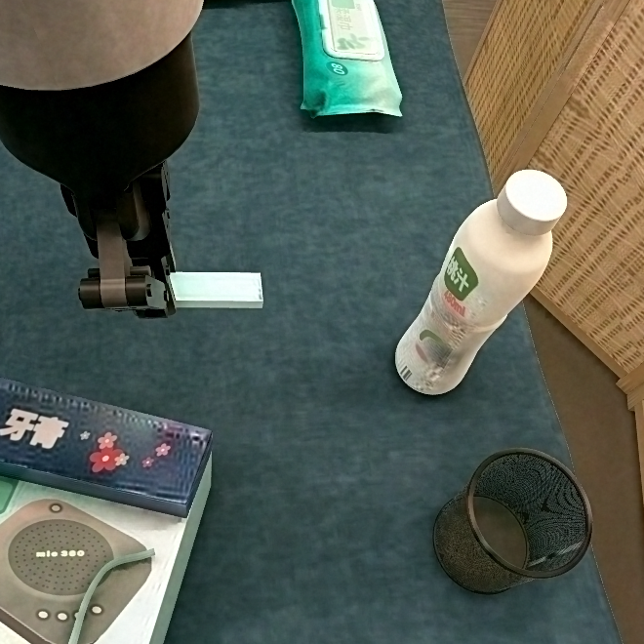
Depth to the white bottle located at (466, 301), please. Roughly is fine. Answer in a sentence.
Its depth is about 49 cm.
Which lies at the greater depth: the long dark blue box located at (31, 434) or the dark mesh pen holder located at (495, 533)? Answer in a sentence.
I think the dark mesh pen holder.
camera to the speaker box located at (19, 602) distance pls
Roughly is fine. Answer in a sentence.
It's 40 cm away.
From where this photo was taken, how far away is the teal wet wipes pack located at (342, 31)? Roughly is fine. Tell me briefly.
Looks like 75 cm.
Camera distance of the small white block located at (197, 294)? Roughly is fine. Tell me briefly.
Estimated at 38 cm.
